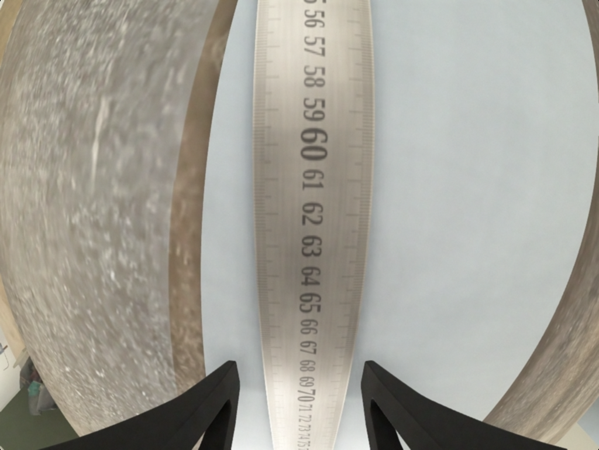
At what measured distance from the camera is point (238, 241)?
80 millimetres

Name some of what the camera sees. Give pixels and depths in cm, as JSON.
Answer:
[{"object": "steel ruler", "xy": [331, 214], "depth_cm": 7.5}]

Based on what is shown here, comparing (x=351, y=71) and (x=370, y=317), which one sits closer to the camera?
(x=351, y=71)

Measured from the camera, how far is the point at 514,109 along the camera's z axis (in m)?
0.07

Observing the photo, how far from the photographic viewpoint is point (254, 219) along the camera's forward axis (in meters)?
0.08

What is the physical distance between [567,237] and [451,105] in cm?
9.8

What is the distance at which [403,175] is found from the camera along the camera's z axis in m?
0.07

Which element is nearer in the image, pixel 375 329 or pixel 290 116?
pixel 290 116

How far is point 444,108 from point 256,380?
12.6cm

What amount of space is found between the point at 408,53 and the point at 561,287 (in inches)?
5.67

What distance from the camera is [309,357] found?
0.09m

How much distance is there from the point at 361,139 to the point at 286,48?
0.04m

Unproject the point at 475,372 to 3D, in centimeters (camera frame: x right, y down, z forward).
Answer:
(9.4, 7.8, 9.8)

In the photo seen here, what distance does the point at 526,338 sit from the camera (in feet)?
0.31

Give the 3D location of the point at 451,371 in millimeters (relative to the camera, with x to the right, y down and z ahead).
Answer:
(74, 71, 97)

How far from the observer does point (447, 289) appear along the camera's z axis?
0.08 metres

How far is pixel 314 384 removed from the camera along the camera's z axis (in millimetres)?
93
